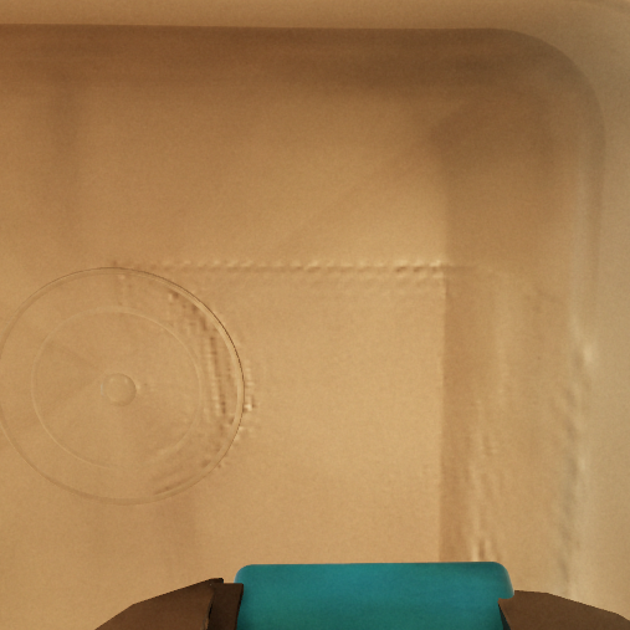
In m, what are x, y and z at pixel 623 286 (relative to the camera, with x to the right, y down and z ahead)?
(0.060, -0.006, 0.168)

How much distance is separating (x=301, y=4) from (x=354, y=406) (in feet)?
0.341

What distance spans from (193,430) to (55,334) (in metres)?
0.038

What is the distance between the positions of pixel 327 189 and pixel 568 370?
0.223ft

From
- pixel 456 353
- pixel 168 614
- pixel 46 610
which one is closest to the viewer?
pixel 168 614

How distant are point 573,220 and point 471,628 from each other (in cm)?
12.3

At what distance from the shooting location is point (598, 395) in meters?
0.186

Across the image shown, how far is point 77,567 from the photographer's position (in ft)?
0.716

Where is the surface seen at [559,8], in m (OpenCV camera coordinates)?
(0.036, -0.046, 0.127)

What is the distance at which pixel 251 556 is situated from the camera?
216 millimetres

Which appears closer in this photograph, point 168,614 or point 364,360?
point 168,614

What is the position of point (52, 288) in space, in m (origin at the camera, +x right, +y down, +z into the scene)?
(-0.058, -0.006, 0.199)

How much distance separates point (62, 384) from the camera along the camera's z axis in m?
0.206

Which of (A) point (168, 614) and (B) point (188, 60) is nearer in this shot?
(A) point (168, 614)

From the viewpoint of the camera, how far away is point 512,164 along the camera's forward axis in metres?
0.189

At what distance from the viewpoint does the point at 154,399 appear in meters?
0.206

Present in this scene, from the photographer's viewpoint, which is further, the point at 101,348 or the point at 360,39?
the point at 101,348

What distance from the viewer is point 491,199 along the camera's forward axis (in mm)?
191

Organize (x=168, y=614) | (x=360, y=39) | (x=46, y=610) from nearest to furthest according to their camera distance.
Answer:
(x=168, y=614), (x=360, y=39), (x=46, y=610)

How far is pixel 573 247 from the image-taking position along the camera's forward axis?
0.622 feet

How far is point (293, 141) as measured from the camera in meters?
0.189

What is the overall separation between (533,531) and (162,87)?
0.134 m

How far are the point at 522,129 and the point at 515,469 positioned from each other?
8.0 cm
